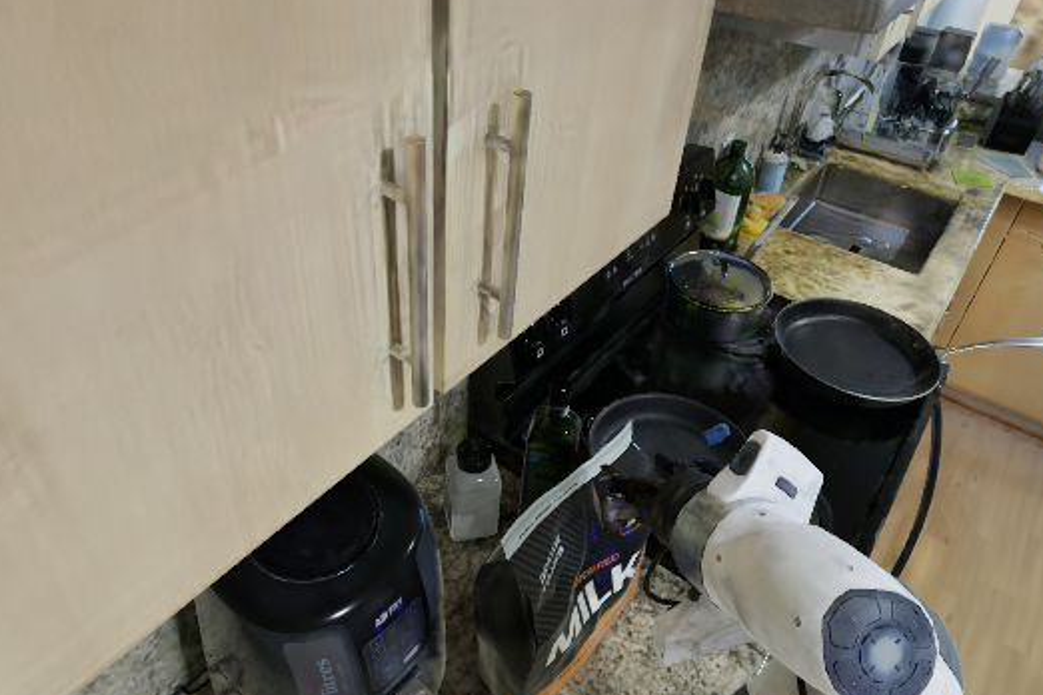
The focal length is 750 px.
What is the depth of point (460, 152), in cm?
50.5
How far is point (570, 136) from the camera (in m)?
0.62
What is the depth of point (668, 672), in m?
1.05
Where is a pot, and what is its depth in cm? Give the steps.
Location: (718, 320)
Opposite edges: (661, 299), (760, 323)
Span in the image = √((760 − 661)² + (323 − 299)²) = 102 px
Physical span ≈ 20.4 cm
Distance from the camera = focal length × physical span ÷ span in the image = 750 × 20.4 ÷ 102 = 150.0 cm
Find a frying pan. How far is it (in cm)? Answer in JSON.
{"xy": [836, 336], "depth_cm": 156.6}
